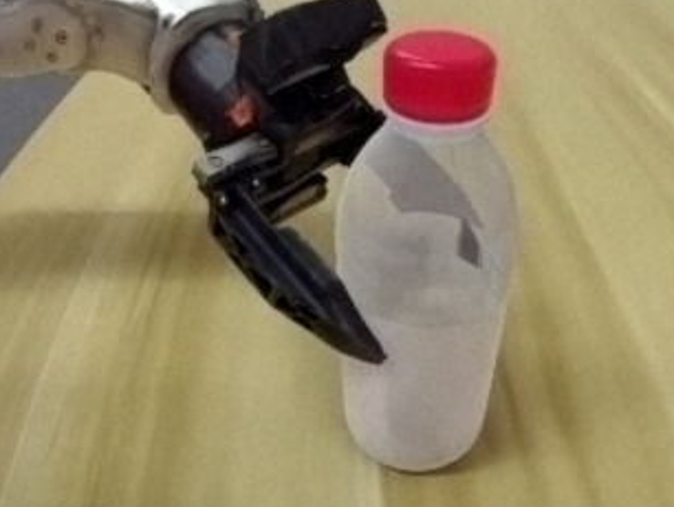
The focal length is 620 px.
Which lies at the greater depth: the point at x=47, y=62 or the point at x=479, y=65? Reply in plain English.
It would be the point at x=47, y=62.

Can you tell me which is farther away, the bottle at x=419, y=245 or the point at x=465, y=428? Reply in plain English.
The point at x=465, y=428.

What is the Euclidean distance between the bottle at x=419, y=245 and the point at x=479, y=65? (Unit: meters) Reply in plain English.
My estimate is 0.052 m.

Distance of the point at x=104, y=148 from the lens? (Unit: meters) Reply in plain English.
Depth: 0.454 m.

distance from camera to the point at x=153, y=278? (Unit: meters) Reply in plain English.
Depth: 0.341 m.

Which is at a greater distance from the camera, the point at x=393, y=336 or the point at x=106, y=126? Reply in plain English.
The more distant is the point at x=106, y=126.

